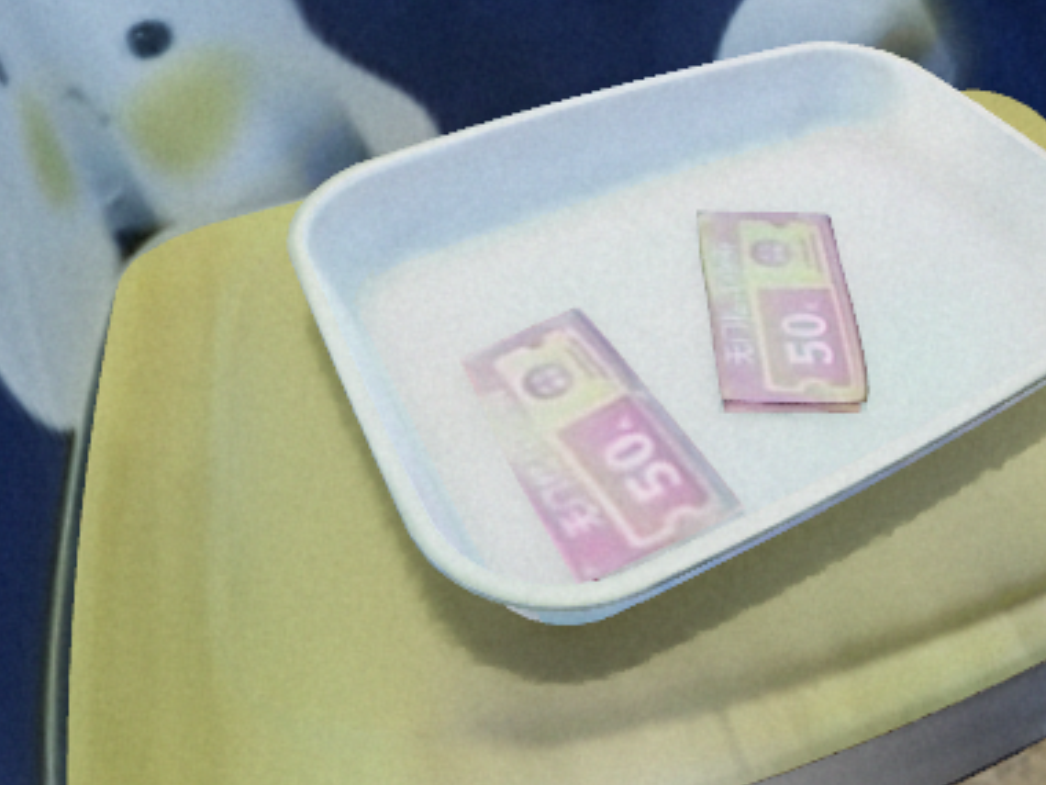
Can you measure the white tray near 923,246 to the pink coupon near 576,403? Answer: About 21.1 centimetres.
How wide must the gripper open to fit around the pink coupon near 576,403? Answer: roughly 6.8 centimetres
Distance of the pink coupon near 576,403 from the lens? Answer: It's 34.9 centimetres away.
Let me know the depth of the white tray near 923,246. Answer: About 40.0 centimetres.
